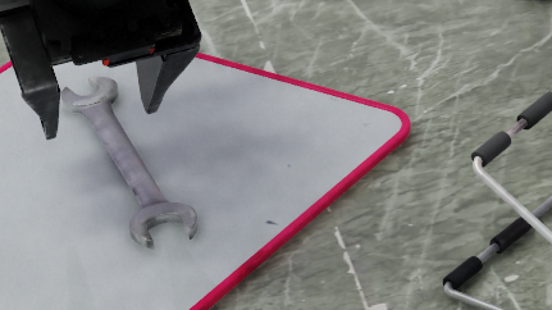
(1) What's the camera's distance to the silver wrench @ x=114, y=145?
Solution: It's 1305 mm away.
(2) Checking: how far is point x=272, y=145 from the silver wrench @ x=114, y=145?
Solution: Looks like 101 mm.
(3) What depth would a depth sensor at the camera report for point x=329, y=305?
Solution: Somewhere near 1155 mm.
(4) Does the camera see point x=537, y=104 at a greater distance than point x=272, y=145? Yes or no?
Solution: No
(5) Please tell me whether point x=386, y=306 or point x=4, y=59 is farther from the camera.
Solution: Point x=4, y=59 is further away.
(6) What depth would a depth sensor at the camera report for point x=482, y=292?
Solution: Somewhere near 1151 mm.
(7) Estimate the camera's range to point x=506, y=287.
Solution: Around 1152 mm.
